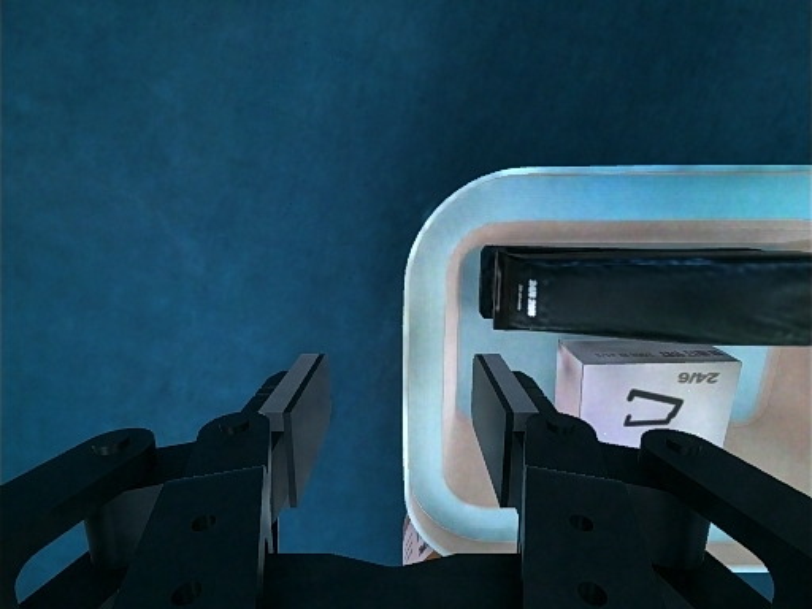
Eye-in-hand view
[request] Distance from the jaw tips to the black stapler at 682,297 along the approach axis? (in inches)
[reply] 0.8 inches
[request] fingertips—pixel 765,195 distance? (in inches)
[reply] 4.8 inches
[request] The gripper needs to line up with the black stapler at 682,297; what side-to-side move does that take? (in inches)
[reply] Right: 3.4 inches
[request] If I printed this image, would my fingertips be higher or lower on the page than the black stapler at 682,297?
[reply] Lower
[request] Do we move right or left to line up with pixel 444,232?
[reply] Right
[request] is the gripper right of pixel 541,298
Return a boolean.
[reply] False
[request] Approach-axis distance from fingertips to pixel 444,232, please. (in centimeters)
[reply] 2.0 centimeters
